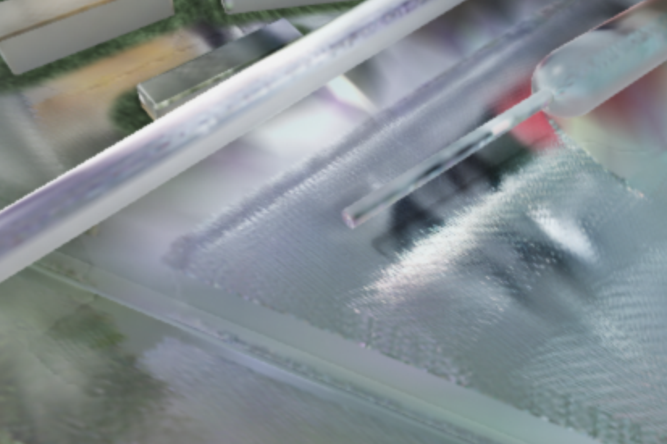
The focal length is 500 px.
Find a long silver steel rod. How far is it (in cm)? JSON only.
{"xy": [7, 255], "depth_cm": 12.0}
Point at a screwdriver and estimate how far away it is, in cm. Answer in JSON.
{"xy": [648, 39], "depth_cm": 18.0}
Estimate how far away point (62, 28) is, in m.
0.160
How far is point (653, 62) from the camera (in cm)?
18.5
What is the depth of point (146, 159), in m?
0.135
